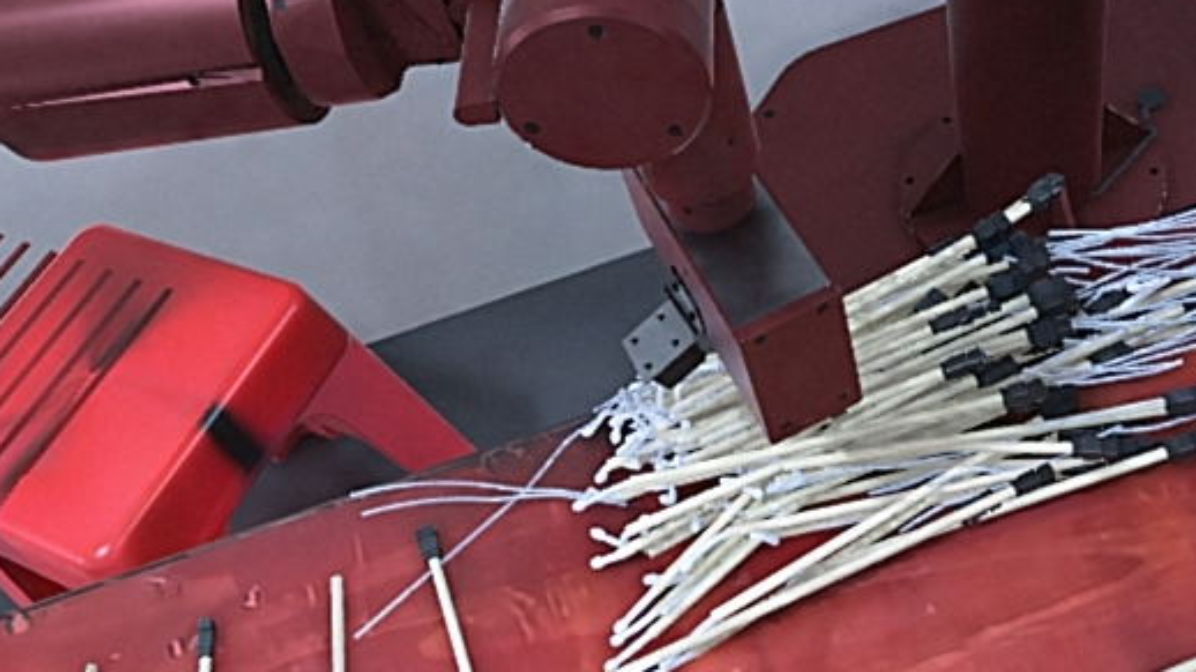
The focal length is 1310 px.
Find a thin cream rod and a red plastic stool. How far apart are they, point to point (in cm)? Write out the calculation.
Thin cream rod: at (1021, 486), depth ≈ 61.9 cm
Red plastic stool: at (130, 446), depth ≈ 103.0 cm
Offset across the image ≈ 59.8 cm
Depth offset = 103.0 - 61.9 = 41.1 cm
Straight-line distance = √(offset across the image² + depth offset²) = √(59.8² + 41.1²) = 72.6 cm
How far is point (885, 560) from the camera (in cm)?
63.2
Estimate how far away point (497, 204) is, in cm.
153.4
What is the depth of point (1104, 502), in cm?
62.5
